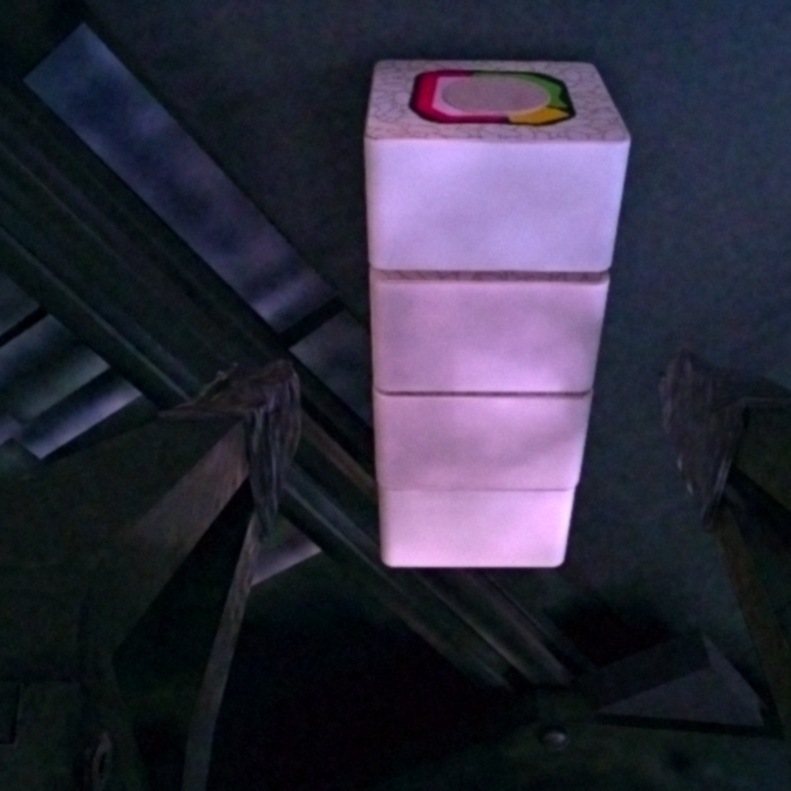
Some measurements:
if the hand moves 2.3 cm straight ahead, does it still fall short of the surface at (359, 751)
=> yes
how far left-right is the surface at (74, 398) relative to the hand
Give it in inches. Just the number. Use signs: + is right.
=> -3.5
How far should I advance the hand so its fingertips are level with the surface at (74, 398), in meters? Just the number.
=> 0.034
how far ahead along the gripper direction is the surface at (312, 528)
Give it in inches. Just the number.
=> 0.6
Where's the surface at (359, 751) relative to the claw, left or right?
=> left
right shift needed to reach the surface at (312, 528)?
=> no
